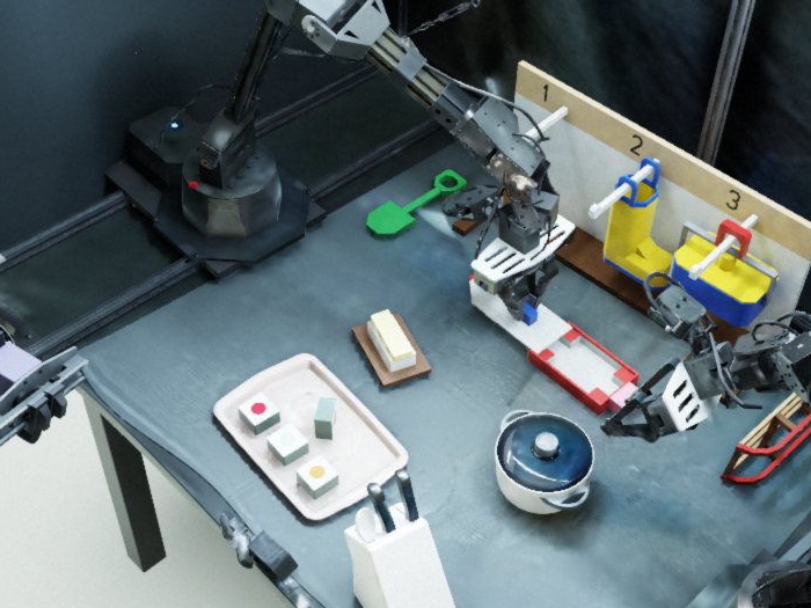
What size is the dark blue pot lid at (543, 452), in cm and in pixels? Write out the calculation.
Physical span ≈ 11.3 cm
Edge pixels: (497, 452), (593, 452)
Span in pixels = 593 - 497 = 96 px
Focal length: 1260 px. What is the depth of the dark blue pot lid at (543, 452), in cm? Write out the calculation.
Depth = focal length × physical span / span in pixels = 1260 × 11.3 / 96 = 148.3 cm
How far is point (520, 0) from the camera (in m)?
1.786
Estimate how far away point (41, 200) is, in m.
1.684
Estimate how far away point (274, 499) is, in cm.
147.3
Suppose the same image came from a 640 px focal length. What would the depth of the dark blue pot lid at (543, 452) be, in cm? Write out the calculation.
Depth = focal length × physical span / span in pixels = 640 × 11.3 / 96 = 75.3 cm
